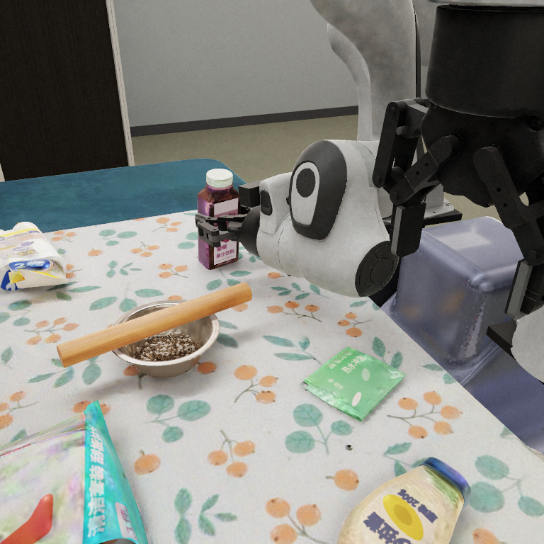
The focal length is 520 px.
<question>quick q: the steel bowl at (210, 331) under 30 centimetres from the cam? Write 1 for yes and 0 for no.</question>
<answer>0</answer>
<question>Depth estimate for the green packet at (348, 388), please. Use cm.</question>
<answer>60</answer>
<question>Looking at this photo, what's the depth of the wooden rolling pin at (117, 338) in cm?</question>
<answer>59</answer>
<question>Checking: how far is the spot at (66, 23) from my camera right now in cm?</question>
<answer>165</answer>
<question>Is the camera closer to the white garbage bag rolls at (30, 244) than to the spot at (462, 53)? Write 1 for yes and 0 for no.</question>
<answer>0</answer>
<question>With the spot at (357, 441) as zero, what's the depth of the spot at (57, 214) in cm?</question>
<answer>51</answer>
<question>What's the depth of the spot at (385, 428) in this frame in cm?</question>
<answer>56</answer>
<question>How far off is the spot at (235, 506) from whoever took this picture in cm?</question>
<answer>47</answer>
